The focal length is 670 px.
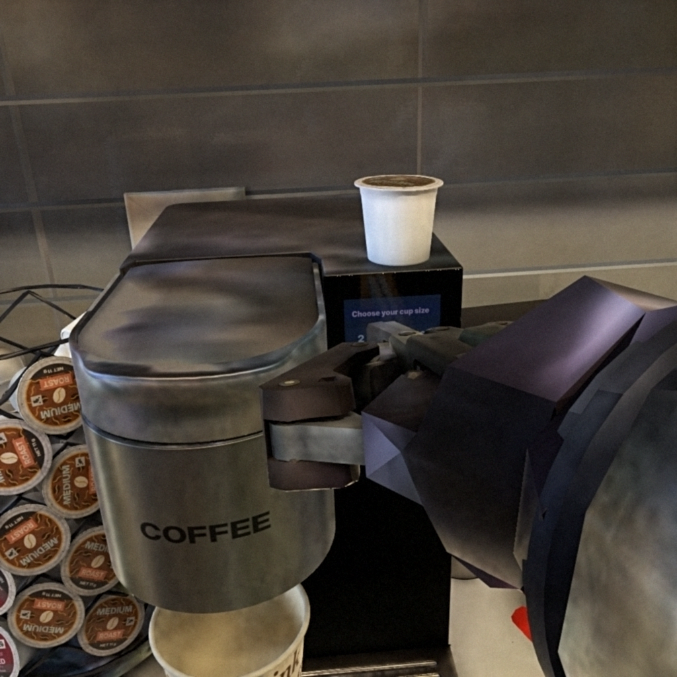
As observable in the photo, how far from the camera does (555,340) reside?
123 mm

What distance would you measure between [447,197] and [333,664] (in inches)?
18.70

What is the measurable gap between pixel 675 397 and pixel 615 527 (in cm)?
1.6

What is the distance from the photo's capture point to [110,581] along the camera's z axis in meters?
0.491

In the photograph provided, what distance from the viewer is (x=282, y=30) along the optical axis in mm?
652

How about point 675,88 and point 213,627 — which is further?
point 675,88

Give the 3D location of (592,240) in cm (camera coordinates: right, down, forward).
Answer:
(28.9, -11.1, 76.5)

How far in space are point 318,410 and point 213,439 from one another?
4.94 inches

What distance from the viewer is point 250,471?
0.291m

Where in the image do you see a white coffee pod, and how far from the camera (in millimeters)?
[402,198], 370 millimeters

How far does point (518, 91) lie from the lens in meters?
0.695

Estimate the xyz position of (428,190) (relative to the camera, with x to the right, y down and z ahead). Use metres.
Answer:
(0.050, -0.082, 0.373)

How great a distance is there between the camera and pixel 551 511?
0.306 feet

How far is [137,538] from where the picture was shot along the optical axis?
1.002 feet

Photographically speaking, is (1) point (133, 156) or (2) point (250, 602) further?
(1) point (133, 156)

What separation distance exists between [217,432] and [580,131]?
0.594 metres

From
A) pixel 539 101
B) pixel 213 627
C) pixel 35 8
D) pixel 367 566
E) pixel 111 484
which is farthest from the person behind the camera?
pixel 539 101

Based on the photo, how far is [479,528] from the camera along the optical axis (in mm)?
122
